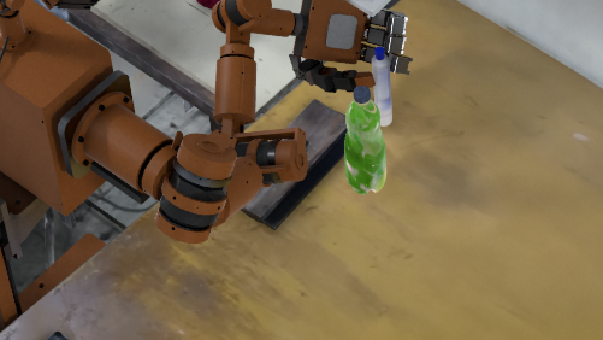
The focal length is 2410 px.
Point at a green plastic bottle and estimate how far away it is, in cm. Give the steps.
Location: (362, 118)
Edges: (344, 147), (384, 147)
Size in the image = 384 - 344 = 40 px
Physical size ~ 7.4 cm
Distance from the camera = focal length * physical size / size in the image = 2410 * 7.4 / 40 = 445.9 cm
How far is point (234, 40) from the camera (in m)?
4.311
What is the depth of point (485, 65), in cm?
462.5
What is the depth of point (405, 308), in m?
4.288
